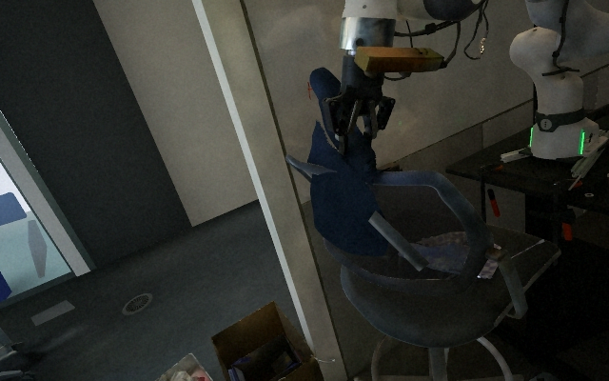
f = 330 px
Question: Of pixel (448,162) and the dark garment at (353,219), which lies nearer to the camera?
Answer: dark garment at (353,219)

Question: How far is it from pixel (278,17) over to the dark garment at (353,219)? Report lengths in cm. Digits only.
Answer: 64.9

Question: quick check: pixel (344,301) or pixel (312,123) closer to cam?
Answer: pixel (312,123)

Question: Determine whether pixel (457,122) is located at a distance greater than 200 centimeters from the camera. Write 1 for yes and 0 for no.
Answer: 0

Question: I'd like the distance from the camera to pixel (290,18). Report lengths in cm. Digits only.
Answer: 96.1

